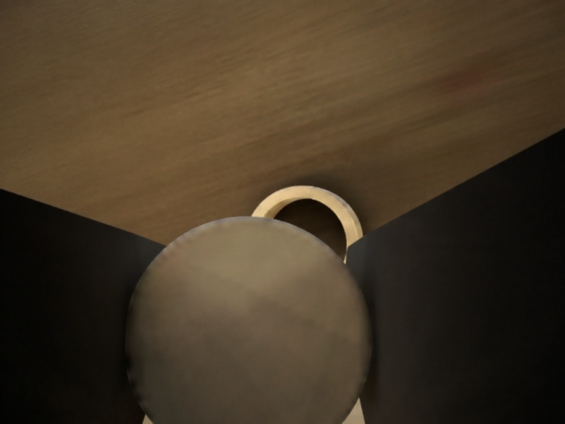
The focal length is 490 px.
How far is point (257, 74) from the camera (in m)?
0.19
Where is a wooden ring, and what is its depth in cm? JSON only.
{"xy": [338, 204], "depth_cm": 16.5}
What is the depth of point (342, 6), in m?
0.18
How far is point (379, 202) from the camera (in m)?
0.18
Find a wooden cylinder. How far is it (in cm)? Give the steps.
Location: (278, 291)
Opposite edges: (126, 320), (370, 320)
Span in the image = 370 - 126 = 244 px
True span ≈ 2.8 cm
Distance from the camera = focal length × true span / span in the image = 490 × 2.8 / 244 = 5.6 cm
